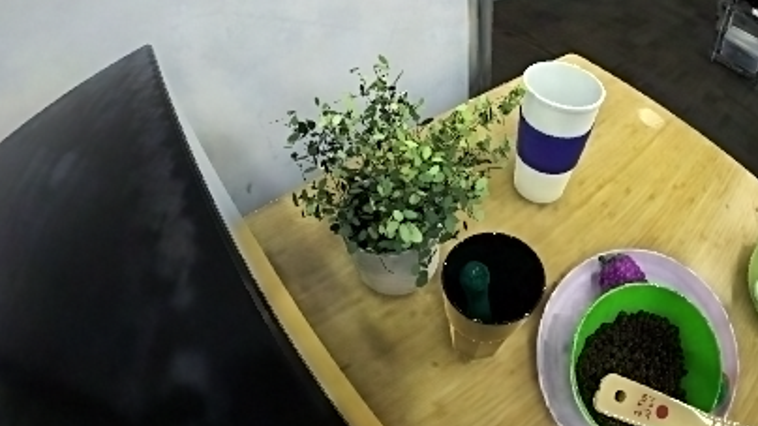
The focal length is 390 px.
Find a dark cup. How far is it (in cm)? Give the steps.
Location: (509, 265)
Opposite edges: (450, 326), (527, 244)
Span in the image = √((527 − 450)² + (326 − 244)²) = 112 px
True span ≈ 8.7 cm
Distance = focal length × true span ÷ span in the image = 390 × 8.7 ÷ 112 = 30.3 cm
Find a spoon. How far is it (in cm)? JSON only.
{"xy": [670, 419], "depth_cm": 18.0}
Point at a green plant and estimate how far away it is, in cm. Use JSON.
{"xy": [383, 228], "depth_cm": 26.3}
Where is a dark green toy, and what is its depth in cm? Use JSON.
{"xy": [473, 289], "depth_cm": 30.3}
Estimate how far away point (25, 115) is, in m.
0.274
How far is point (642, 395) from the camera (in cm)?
19.7
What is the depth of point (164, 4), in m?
0.322
